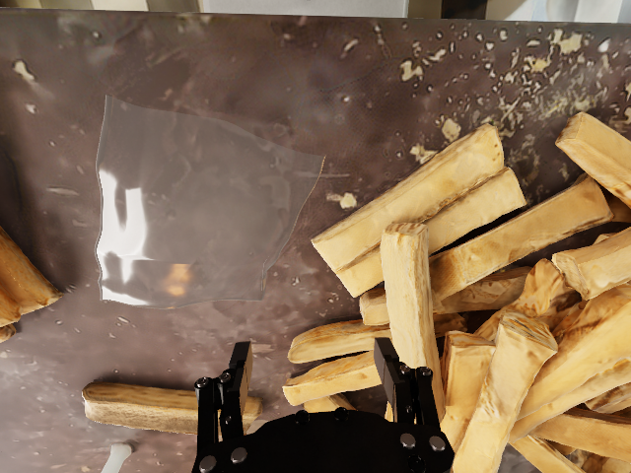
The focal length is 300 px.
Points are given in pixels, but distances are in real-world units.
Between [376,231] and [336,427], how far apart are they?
17.8 cm

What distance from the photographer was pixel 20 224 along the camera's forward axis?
10.43 inches

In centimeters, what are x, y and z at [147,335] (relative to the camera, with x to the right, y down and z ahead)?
(-17.6, 10.4, 31.7)

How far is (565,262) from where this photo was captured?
23.8 centimetres

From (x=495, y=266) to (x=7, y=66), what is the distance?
41.3 cm

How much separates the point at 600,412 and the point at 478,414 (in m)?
0.136

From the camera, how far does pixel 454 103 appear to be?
0.817 feet

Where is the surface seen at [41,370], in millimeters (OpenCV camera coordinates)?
(-292, 143, 325)

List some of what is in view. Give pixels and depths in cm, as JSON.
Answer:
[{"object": "clear plastic bag", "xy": [207, 190], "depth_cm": 21.7}, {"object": "tan stick", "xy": [138, 415], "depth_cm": 32.6}]

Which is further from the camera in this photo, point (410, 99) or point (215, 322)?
point (215, 322)

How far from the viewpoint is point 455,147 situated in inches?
10.01

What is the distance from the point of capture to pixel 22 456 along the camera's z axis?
0.373 m

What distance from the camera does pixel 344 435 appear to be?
0.111 m

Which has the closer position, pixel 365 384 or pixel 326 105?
pixel 326 105

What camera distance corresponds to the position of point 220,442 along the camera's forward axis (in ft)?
0.358

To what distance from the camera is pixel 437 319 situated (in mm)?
301

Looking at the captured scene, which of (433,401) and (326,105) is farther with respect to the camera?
(326,105)

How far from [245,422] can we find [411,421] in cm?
29.0
